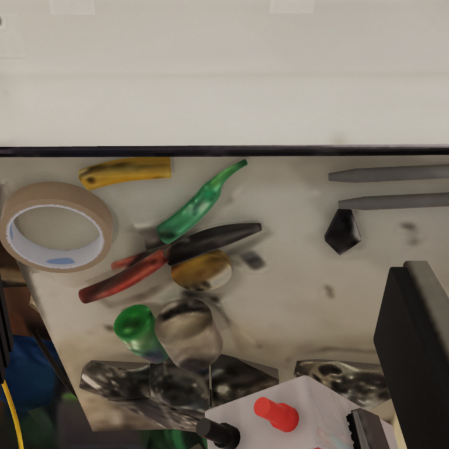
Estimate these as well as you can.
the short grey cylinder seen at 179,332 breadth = 0.051 m
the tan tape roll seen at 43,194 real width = 0.086 m
